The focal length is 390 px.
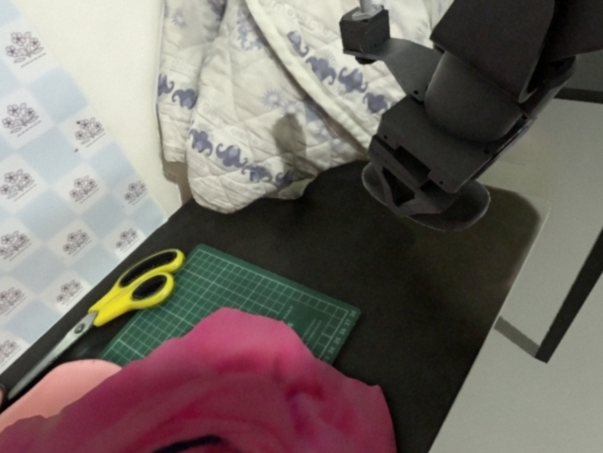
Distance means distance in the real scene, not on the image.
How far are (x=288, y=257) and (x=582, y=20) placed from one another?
12.44 inches

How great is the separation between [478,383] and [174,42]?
100.3 cm

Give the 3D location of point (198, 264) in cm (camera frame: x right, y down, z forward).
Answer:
(-12.1, 4.6, 44.3)

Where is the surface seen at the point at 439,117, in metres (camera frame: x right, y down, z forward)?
(0.082, -0.064, 0.238)

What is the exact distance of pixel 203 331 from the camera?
0.31 meters

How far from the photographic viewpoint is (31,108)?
369mm

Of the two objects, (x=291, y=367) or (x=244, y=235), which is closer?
(x=291, y=367)

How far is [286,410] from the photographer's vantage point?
290 mm

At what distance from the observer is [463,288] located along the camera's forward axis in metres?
0.35

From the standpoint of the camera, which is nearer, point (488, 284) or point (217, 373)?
point (217, 373)

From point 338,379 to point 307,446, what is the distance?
0.189ft

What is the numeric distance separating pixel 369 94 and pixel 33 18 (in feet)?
1.06

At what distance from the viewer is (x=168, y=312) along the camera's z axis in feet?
1.33

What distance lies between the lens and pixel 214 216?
0.50 metres

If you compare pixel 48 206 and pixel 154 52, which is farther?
pixel 154 52

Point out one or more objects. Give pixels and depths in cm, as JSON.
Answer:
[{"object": "yellow handled scissors", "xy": [111, 309], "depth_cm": 41.1}]

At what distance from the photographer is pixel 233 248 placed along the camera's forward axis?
0.45 meters

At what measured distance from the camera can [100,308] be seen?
0.42 m
